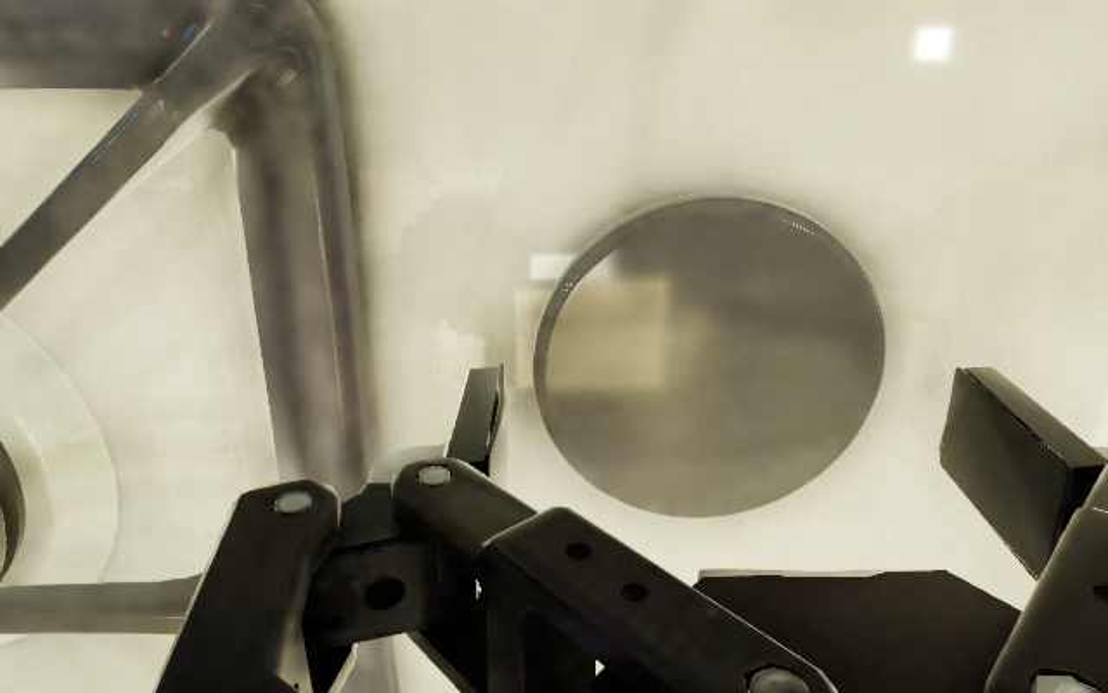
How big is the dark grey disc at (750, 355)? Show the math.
True size: about 7.1 cm
Edges: (533, 355), (885, 355)
Size in the image = 885 - 533 = 352 px
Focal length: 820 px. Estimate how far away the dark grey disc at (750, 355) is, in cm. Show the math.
Depth = focal length * true size / size in the image = 820 * 7.1 / 352 = 16.5 cm
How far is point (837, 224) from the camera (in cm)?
16.2
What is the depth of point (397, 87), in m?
0.152
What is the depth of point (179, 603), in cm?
16.2
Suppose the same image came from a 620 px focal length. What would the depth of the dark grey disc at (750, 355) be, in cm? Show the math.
Depth = focal length * true size / size in the image = 620 * 7.1 / 352 = 12.5 cm
